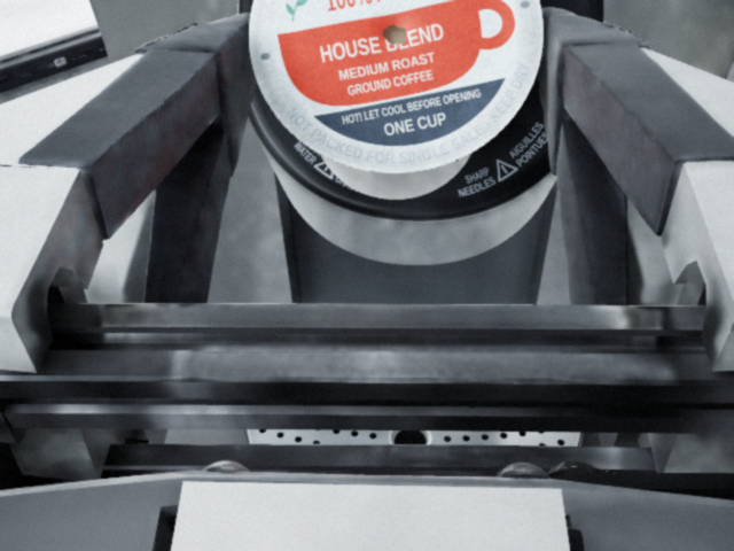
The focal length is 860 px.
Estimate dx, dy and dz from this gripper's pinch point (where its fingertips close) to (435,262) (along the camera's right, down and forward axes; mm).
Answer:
(17, 42, 117)

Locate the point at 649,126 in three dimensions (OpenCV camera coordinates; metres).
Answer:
(0.032, -0.017, 0.098)

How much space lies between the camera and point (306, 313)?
90mm

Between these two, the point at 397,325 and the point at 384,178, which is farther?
the point at 384,178

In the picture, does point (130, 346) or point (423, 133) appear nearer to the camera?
point (130, 346)

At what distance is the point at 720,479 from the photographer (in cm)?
7.6

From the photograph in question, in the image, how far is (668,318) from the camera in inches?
3.48

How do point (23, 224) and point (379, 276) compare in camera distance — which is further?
point (379, 276)

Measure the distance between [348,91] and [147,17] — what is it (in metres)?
0.18

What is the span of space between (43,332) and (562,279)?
32.7 centimetres

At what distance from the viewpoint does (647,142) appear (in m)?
0.10

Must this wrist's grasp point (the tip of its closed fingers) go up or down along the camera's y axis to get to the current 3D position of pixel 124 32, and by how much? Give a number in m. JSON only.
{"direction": "up", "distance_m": 0.041}

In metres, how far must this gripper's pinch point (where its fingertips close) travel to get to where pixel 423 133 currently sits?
0.03

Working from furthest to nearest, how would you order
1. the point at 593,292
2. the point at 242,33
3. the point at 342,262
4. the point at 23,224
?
the point at 342,262 > the point at 242,33 > the point at 593,292 > the point at 23,224

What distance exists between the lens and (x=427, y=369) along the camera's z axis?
0.09 metres

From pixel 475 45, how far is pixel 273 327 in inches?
3.08

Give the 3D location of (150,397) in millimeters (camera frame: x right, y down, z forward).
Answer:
(-22, 12, 88)

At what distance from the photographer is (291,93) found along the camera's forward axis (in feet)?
0.48

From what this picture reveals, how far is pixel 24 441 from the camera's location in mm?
103

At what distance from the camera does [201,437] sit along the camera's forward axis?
467 mm

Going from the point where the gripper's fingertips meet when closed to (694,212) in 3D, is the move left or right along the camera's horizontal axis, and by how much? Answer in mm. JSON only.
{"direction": "right", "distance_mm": 28}

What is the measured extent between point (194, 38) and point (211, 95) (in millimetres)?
11

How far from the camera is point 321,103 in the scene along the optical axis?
14.6 centimetres

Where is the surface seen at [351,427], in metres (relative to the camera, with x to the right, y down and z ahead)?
(-0.002, 0.016, 0.091)

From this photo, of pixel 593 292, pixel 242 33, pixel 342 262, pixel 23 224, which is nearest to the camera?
pixel 23 224

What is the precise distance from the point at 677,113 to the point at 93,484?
0.08 metres

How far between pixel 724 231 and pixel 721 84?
38 millimetres
